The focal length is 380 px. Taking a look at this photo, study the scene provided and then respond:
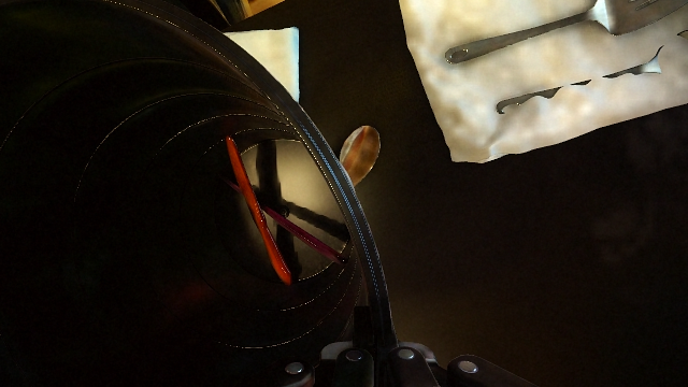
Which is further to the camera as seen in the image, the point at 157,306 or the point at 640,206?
the point at 640,206

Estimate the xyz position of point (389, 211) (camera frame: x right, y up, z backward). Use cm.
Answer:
(6.0, -2.3, -49.4)

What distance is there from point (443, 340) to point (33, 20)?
507 millimetres

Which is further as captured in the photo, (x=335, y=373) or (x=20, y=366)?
(x=20, y=366)

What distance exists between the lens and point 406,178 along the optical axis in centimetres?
48.5

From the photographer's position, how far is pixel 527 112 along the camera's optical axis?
16.53 inches

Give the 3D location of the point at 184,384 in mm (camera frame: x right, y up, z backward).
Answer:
(-124, -148, -292)

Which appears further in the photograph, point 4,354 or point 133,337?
point 133,337

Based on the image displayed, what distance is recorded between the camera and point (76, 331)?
277 millimetres

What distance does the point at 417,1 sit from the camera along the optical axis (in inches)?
17.25

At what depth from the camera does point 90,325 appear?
286mm

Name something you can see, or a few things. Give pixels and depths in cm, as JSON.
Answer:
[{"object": "wooden spoon", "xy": [359, 156], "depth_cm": 48.9}, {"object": "purple plastic knife", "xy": [282, 221], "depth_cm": 38.4}, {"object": "orange plastic knife", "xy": [238, 166], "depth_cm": 37.7}, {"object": "metal slotted spatula", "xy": [610, 13], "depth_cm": 40.4}]

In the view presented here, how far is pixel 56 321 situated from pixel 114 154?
0.13 m

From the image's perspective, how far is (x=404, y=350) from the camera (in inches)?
4.91

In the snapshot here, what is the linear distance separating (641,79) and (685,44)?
0.05m

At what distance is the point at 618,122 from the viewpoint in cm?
42.2

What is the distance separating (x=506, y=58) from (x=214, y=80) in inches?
13.93

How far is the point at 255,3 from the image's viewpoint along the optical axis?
1262 mm
